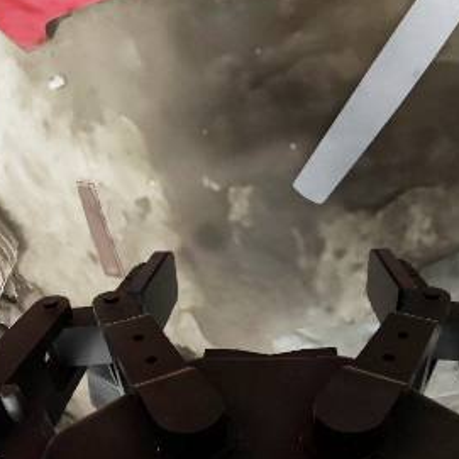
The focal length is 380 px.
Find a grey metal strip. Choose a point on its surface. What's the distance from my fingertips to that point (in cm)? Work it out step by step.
Where the fingertips would meet: at (271, 270), depth: about 14.8 cm
Grey metal strip: at (326, 161), depth: about 21.8 cm
Ahead = object depth - fingertip depth = 21.8 - 14.8 = 7.0 cm
Right of the fingertips: about 3.1 cm
Down from the fingertips: about -4.7 cm
Total distance = sqrt(ahead^2 + right^2 + down^2) = sqrt(7.0^2 + 3.1^2 + (-4.7)^2) = 9.0 cm
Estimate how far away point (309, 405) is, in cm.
6.3
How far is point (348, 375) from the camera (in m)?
0.06
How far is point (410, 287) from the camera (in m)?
0.11
